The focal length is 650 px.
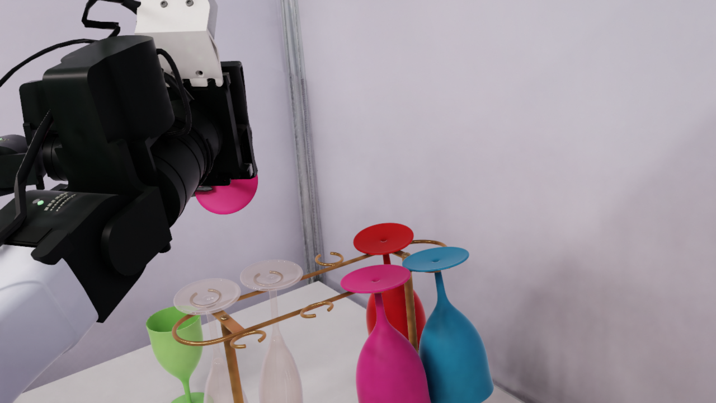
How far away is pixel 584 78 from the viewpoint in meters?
0.840

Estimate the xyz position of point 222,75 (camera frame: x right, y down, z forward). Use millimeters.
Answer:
(-103, -96, 500)

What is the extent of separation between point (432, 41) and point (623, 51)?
1.123ft

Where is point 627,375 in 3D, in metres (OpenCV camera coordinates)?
(0.373, 0.240, 0.906)

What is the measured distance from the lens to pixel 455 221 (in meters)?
1.120

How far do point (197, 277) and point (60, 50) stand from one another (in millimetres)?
524

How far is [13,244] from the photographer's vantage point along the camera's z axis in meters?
0.388

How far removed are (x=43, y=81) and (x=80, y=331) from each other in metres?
0.147

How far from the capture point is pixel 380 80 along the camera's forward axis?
1.190 metres

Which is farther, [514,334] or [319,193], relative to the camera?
[319,193]

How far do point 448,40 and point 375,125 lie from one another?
10.38 inches

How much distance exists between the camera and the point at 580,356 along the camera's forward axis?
968 millimetres

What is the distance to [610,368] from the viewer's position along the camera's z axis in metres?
0.927

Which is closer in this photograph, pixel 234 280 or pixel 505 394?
pixel 505 394

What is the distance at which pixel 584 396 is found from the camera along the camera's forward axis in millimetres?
981

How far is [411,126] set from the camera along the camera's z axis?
45.29 inches

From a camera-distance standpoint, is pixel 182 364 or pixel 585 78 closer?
pixel 585 78
